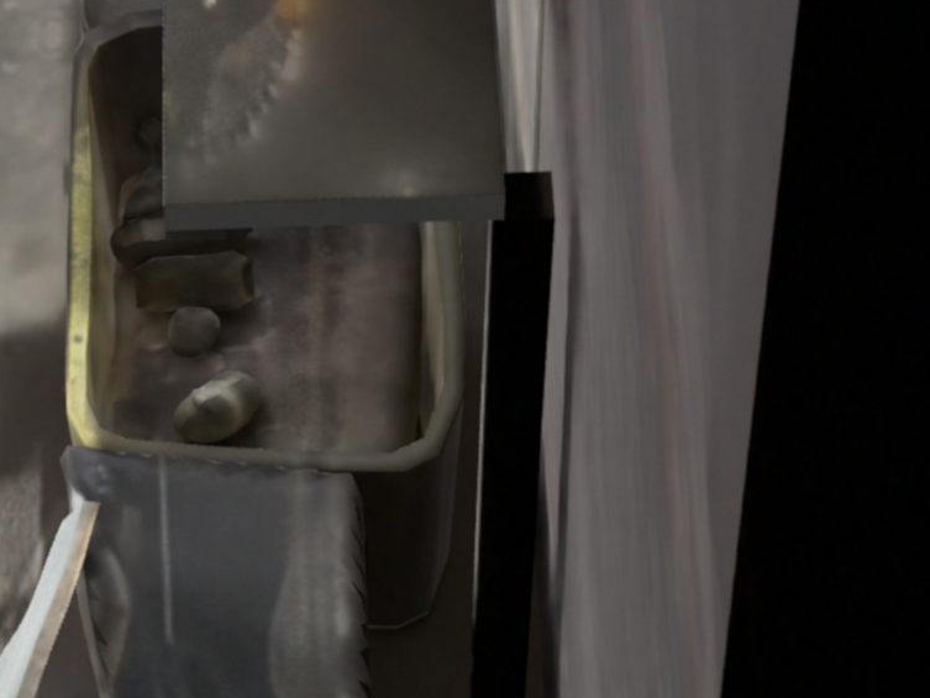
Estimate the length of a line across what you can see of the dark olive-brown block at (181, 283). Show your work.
Actual size ≈ 12.3 cm
Endpoints: (134, 286), (253, 279)
Size in pixels = √((253 − 134)² + (286 − 279)²) = 119 px
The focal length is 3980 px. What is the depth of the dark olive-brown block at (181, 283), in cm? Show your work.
Distance from the camera = focal length × actual size / size in pixels = 3980 × 12.3 / 119 = 411.4 cm
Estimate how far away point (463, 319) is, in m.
3.889
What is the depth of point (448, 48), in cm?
328.2
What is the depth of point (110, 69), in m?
4.147
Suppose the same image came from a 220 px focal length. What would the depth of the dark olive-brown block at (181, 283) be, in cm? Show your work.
Distance from the camera = focal length × actual size / size in pixels = 220 × 12.3 / 119 = 22.7 cm
